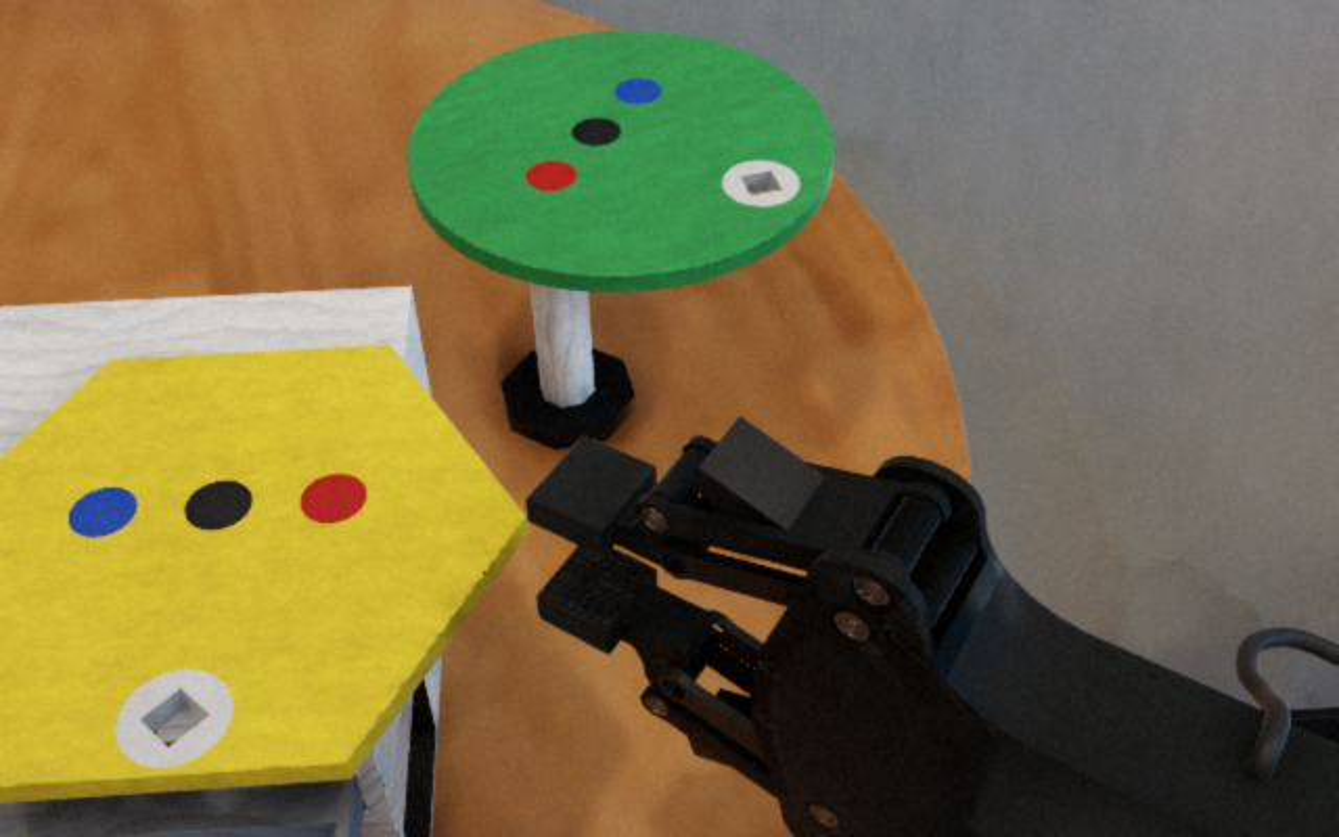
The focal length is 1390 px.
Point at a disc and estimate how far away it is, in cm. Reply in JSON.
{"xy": [580, 153], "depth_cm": 38.7}
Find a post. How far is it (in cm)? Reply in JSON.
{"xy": [586, 386], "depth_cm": 42.9}
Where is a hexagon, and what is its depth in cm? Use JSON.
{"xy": [243, 559], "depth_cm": 28.2}
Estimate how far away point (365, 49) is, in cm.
59.3
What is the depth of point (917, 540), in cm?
21.3
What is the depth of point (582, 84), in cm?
41.2
